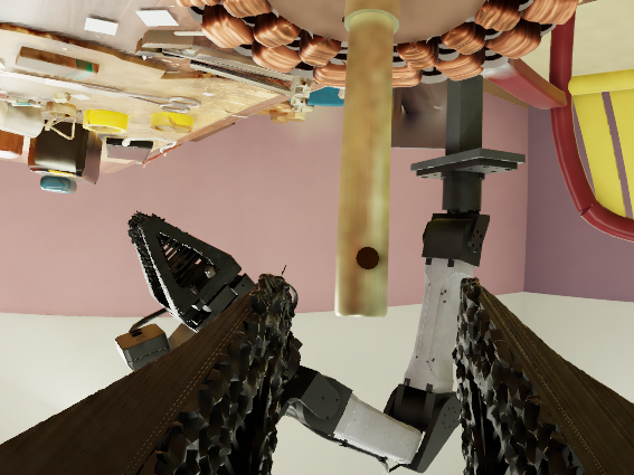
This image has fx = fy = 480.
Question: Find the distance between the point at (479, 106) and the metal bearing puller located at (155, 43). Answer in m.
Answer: 0.573

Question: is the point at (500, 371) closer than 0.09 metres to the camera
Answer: yes

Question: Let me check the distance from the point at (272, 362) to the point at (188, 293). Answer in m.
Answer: 0.310

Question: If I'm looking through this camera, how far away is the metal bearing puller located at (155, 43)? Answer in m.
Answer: 0.260

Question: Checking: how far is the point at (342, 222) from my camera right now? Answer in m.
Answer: 0.119

